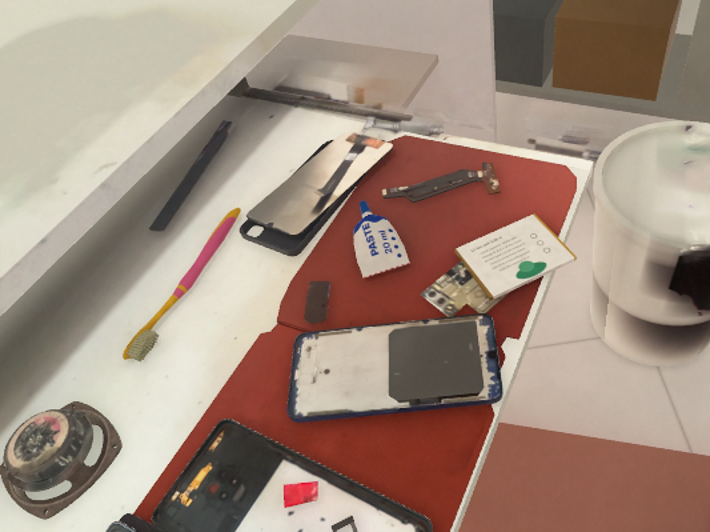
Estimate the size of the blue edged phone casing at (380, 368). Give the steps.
True span ~ 16.1 cm
Edges: (290, 378), (498, 357)
Apparent span = sqrt((498 - 290)**2 + (378 - 357)**2) = 209 px
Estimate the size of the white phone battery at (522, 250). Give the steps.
True span ~ 8.5 cm
Edges: (471, 275), (555, 235)
Apparent span = sqrt((555 - 471)**2 + (275 - 235)**2) = 93 px
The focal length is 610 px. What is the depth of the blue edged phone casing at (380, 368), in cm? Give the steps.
Depth = focal length * true span / apparent span = 610 * 16.1 / 209 = 47.0 cm
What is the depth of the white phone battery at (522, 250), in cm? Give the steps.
Depth = focal length * true span / apparent span = 610 * 8.5 / 93 = 55.8 cm
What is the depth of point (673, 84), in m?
1.773
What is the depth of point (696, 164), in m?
1.135
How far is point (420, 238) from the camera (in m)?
0.563
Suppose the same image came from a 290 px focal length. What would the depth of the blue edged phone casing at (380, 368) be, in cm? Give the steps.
Depth = focal length * true span / apparent span = 290 * 16.1 / 209 = 22.3 cm
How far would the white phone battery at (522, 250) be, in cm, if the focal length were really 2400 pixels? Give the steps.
Depth = focal length * true span / apparent span = 2400 * 8.5 / 93 = 219.4 cm
